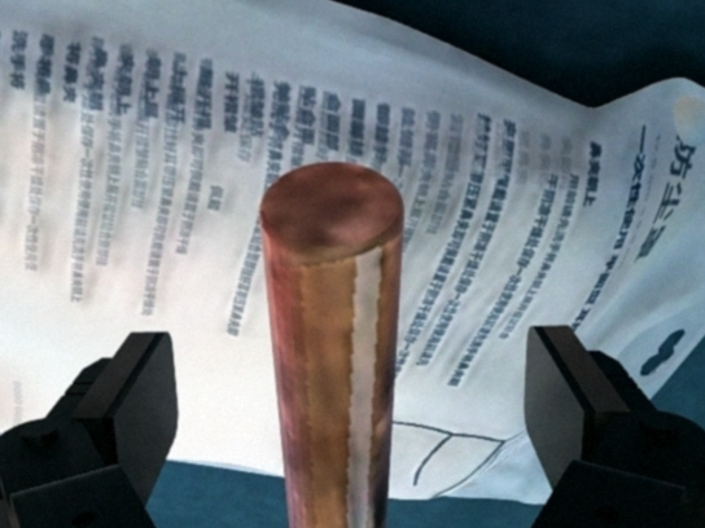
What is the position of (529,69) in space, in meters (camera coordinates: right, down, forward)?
(0.055, -0.060, 0.250)

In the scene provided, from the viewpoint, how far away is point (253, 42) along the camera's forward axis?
8.45 inches

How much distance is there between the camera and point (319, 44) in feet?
0.712

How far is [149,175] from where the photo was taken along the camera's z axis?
0.717ft

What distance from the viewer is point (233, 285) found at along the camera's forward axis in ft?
0.821

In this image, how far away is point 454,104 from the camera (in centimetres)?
22.7

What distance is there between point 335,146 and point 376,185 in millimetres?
88

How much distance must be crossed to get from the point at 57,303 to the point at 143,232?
0.145 feet

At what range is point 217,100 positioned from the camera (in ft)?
0.696

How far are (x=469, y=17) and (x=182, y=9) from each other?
84 millimetres

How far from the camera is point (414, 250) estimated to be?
240 mm

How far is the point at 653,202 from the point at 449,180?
6.9 cm

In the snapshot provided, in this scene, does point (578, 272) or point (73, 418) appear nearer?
point (73, 418)

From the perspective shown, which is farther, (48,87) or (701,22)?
(701,22)

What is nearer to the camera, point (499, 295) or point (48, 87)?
point (48, 87)

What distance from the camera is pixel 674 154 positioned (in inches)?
9.72

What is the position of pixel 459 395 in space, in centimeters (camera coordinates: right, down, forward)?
(3.7, 4.6, 28.1)
